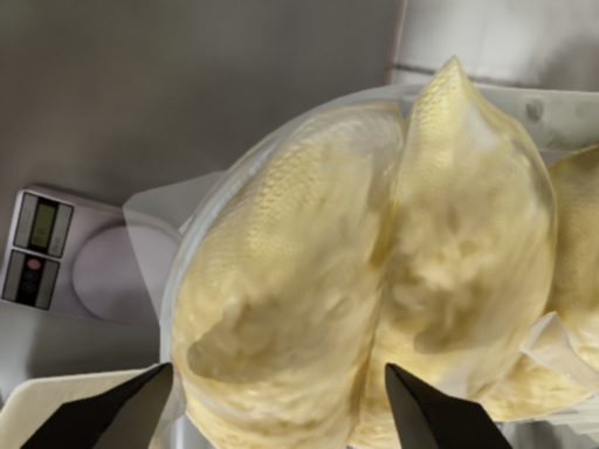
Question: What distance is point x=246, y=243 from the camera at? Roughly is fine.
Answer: It's roughly 12 cm from the lens.

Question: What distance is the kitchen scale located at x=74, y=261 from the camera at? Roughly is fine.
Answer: It's roughly 57 cm from the lens.

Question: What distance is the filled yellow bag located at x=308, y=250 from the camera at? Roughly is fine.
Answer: It's roughly 12 cm from the lens.

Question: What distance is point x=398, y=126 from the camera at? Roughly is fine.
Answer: It's roughly 13 cm from the lens.

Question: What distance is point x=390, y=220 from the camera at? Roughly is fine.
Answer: It's roughly 13 cm from the lens.

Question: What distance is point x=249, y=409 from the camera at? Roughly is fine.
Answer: It's roughly 13 cm from the lens.

